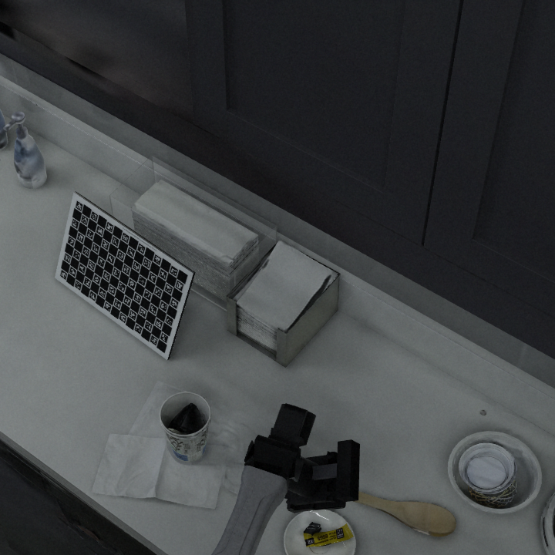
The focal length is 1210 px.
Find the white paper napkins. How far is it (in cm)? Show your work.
Position in the image: (150, 465)
Edge pixels: (101, 461), (221, 477)
Apparent size = sqrt((221 - 101)^2 + (477 - 461)^2) = 121 px
Physical size ≈ 21.8 cm
Distance = focal length * physical size / apparent size = 1210 * 21.8 / 121 = 218.0 cm
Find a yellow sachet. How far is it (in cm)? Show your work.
Position in the image: (311, 540)
Edge pixels: (305, 541), (350, 531)
Apparent size = sqrt((350 - 305)^2 + (541 - 531)^2) = 46 px
Physical size ≈ 7.9 cm
Distance = focal length * physical size / apparent size = 1210 * 7.9 / 46 = 207.8 cm
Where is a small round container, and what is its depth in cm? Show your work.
Position in the image: (489, 475)
Edge pixels: (458, 467), (513, 467)
Apparent size = 513 - 458 = 55 px
Physical size ≈ 9.1 cm
Distance = focal length * physical size / apparent size = 1210 * 9.1 / 55 = 200.2 cm
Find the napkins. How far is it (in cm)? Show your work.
Position in the image: (287, 284)
Edge pixels: (263, 323), (308, 256)
Apparent size = sqrt((308 - 263)^2 + (323 - 256)^2) = 81 px
Physical size ≈ 15.8 cm
Distance = focal length * physical size / apparent size = 1210 * 15.8 / 81 = 236.0 cm
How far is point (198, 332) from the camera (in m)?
2.333
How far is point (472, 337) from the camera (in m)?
2.145
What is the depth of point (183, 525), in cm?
209.8
